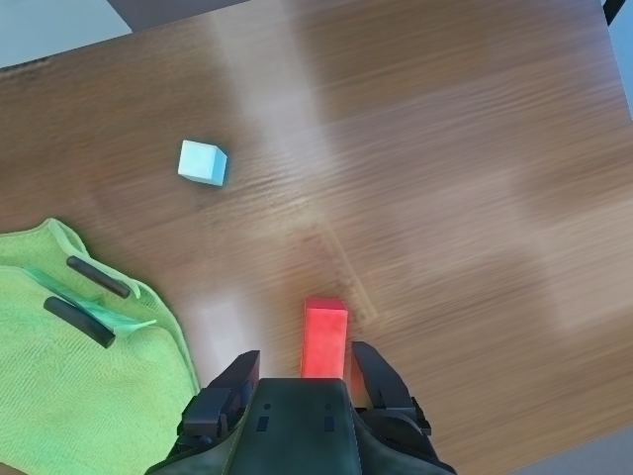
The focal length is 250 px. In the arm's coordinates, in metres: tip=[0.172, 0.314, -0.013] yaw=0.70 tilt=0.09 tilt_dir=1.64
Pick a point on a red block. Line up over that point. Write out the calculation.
Red block: pixel (322, 357)
Going straight down, the gripper lands at: (305, 341)
Gap right in the picture ~ 0.012 m
Gap up in the picture ~ -0.012 m
Picture right, in the arm's axes = (cos(yaw), sin(yaw)) = (cos(0.70), sin(0.70)) = (0.765, 0.644)
Picture up, in the arm's axes = (-sin(yaw), cos(yaw)) = (-0.644, 0.765)
Move = gap right * picture right + gap up * picture up = 0.012 * (0.765, 0.644) + (-0.012) * (-0.644, 0.765) = (0.017, -0.001) m
Target = tip + move = (0.172, 0.314) + (0.017, -0.001) = (0.189, 0.313) m
Distance to move = sqrt(0.017**2 + (-0.001)**2) = 0.017 m
Lined up before moving (within 0.02 m)? 0.017 < 0.02, so yes
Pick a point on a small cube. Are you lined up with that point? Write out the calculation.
Small cube: pixel (204, 158)
Going straight down, the gripper lands at: (305, 341)
Gap right in the picture ~ -0.069 m
Gap up in the picture ~ 0.126 m
Picture right, in the arm's axes = (cos(yaw), sin(yaw)) = (cos(0.70), sin(0.70)) = (0.765, 0.644)
Picture up, in the arm's axes = (-sin(yaw), cos(yaw)) = (-0.644, 0.765)
Move = gap right * picture right + gap up * picture up = -0.069 * (0.765, 0.644) + 0.126 * (-0.644, 0.765) = (-0.134, 0.052) m
Target = tip + move = (0.172, 0.314) + (-0.134, 0.052) = (0.038, 0.366) m
Distance to move = sqrt((-0.134)**2 + 0.052**2) = 0.144 m
Lined up (within 0.02 m)? 0.144 >= 0.02, so no
